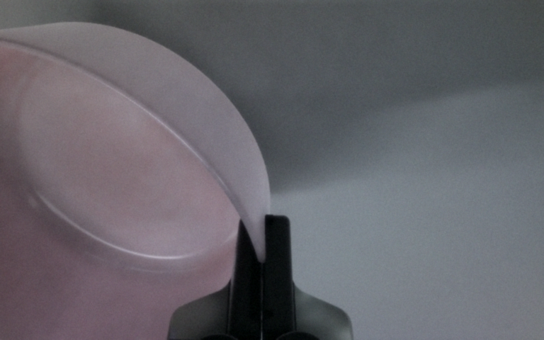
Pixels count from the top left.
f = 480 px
Operator: So how far is the surface at (156, 47) from the surface at (287, 109)? [millimeters]
Robot: 67 millimetres
Operator: So how far away from us is the surface at (329, 3) in this picture? [millimeters]
Robot: 154 millimetres
Operator: Any idea how far the surface at (62, 250) is from the surface at (206, 102)? [millimeters]
Robot: 103 millimetres
Operator: Which is the far one, the surface at (206, 102) or the surface at (496, 129)?
Robot: the surface at (496, 129)
